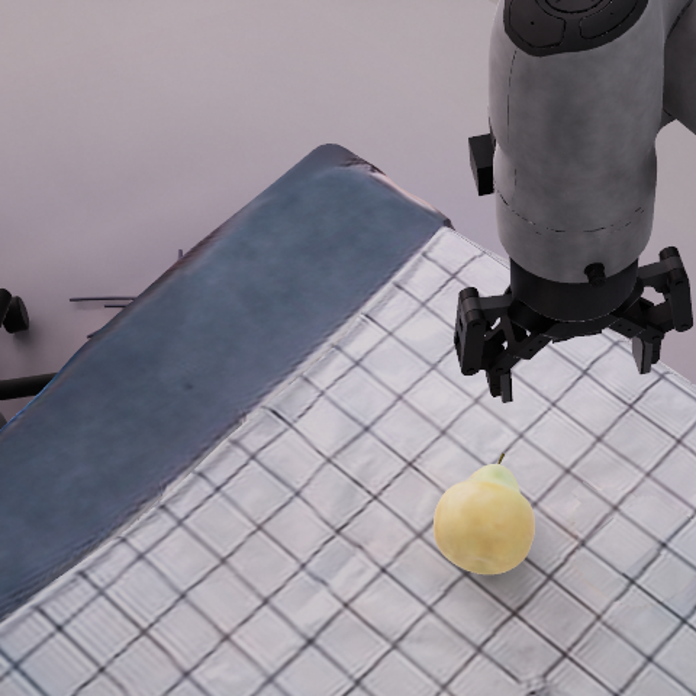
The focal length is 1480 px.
- Before I do anything, I need to know how wide the yellow fruit seen at (498, 511) is. Reply in plain English.
- roughly 0.073 m
- Say the depth of the yellow fruit seen at (498, 511). Reply in plain English.
- Roughly 1.051 m from the viewpoint.
